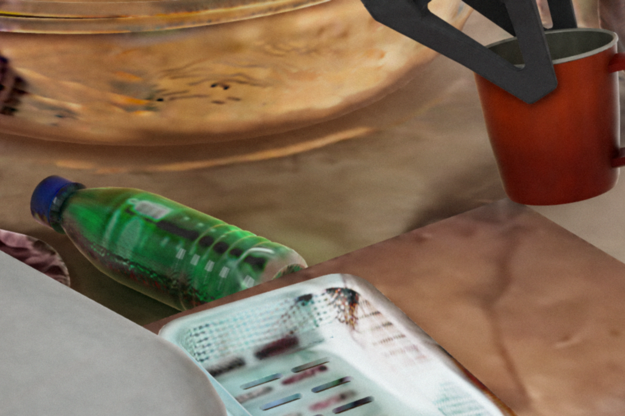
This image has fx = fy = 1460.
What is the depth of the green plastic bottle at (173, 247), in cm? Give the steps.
Real size ~ 5.2 cm
Opposite edges: (153, 298), (190, 207)
Size in the image = sqrt((190 - 153)**2 + (298 - 207)**2) = 98 px
Depth = focal length * real size / size in the image = 1460 * 5.2 / 98 = 77.5 cm
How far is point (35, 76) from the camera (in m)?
0.87
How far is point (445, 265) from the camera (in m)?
0.69
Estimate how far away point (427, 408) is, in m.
0.58
